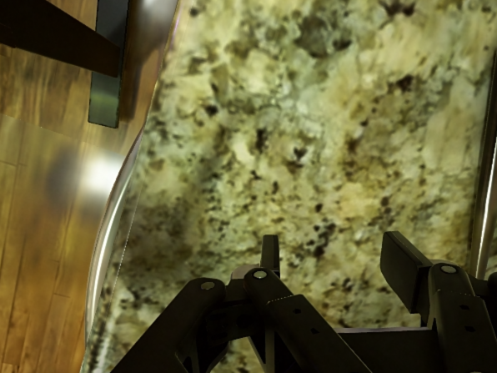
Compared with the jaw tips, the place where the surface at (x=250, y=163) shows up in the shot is higher.
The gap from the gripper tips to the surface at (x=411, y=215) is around 13.1 centimeters.
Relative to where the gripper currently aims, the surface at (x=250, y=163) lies 4.1 centimeters to the left and 2.5 centimeters up.
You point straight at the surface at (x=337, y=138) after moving 1.9 centimeters to the right and 4.0 centimeters up.
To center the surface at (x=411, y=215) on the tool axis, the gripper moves 8.4 centimeters to the right and 1.9 centimeters down.
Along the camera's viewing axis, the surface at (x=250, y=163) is 23.6 centimeters out.
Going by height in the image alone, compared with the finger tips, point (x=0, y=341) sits lower.
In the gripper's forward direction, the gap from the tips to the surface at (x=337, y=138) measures 9.4 centimeters.
